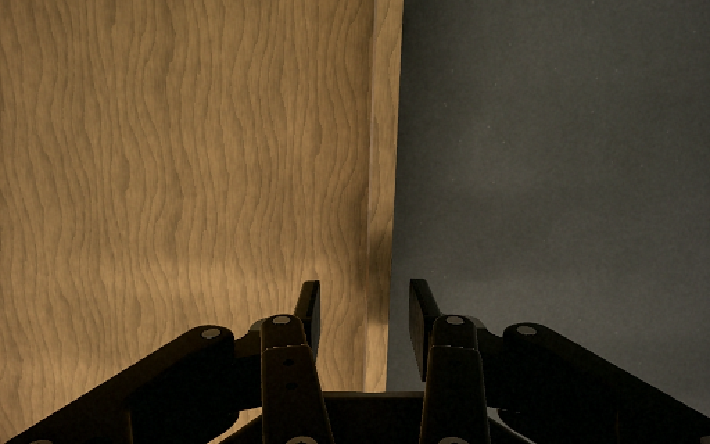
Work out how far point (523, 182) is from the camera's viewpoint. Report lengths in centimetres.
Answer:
Roughly 19.5 centimetres.
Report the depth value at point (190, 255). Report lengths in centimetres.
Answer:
Roughly 20.0 centimetres.
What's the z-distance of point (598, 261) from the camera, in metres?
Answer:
Looks like 0.204 metres.
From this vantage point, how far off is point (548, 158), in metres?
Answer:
0.192 metres or so.
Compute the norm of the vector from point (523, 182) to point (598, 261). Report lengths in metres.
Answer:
Straight line: 0.051 metres.
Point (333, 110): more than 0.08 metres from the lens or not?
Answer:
yes
